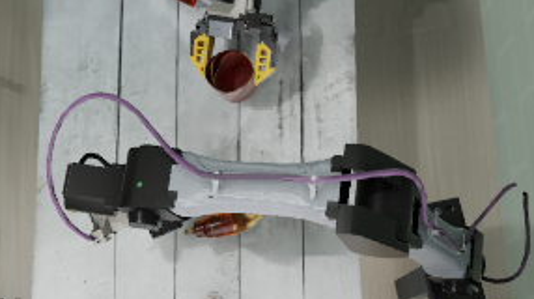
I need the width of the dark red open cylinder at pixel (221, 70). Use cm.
8.2 centimeters

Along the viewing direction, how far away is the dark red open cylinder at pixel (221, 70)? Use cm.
117.4 centimeters

